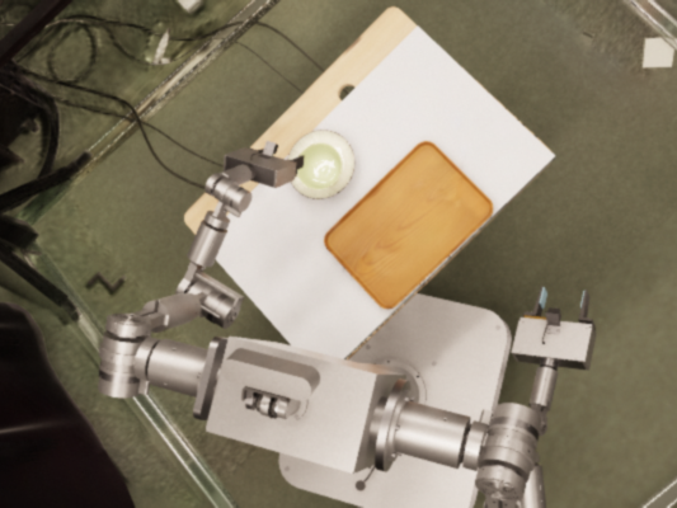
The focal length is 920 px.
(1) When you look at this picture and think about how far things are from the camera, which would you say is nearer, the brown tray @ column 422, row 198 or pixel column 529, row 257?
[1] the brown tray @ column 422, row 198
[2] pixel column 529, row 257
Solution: [1] the brown tray @ column 422, row 198
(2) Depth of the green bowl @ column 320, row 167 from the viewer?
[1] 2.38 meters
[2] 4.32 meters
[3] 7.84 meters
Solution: [1] 2.38 meters
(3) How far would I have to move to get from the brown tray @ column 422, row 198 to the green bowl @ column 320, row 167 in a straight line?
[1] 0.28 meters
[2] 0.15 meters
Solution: [1] 0.28 meters
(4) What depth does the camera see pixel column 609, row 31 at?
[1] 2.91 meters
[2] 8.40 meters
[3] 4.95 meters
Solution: [1] 2.91 meters
